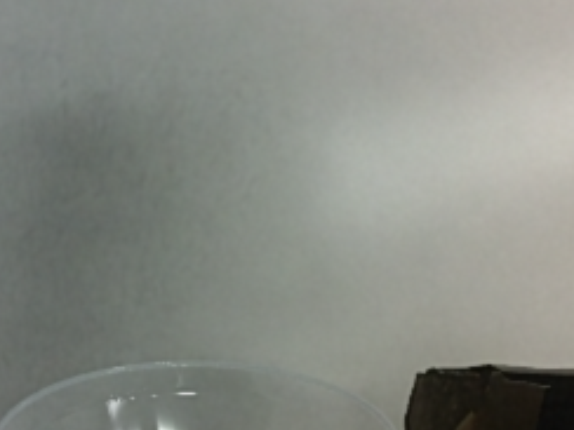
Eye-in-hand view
Q: Would pixel (570,31) be more than 3.5 inches from the camera in this shot? Answer yes or no.
A: yes
Q: Would pixel (92,71) be more than 2 inches from the camera in this shot? Answer yes or no.
A: yes
Q: Would pixel (137,45) be more than 9.7 inches from the camera in this shot? Answer yes or no.
A: no
Q: Would pixel (149,325) be more than 3.3 inches from the camera in this shot? Answer yes or no.
A: yes
Q: Would pixel (184,128) be more than 9.9 inches from the camera in this shot? Answer yes or no.
A: no
Q: Would pixel (506,200) be more than 7.9 inches from the camera in this shot? Answer yes or no.
A: no
